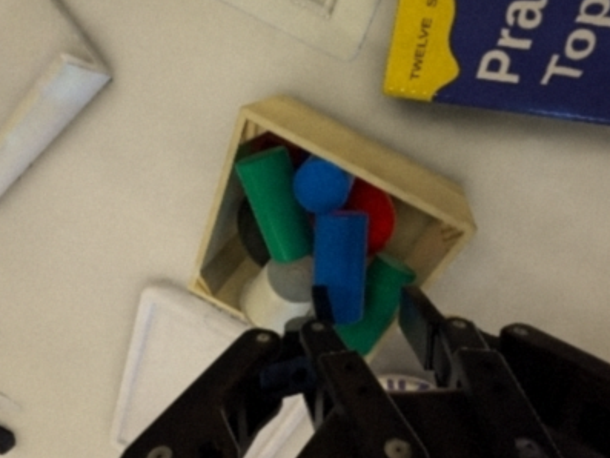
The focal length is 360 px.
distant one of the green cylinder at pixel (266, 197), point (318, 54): Point (318, 54)
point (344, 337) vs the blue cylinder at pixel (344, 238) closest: The blue cylinder at pixel (344, 238)
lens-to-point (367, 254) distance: 218 mm
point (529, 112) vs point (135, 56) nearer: Point (529, 112)
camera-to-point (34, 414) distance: 540 mm
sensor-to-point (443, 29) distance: 160 mm
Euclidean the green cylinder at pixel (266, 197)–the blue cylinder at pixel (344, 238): 46 mm
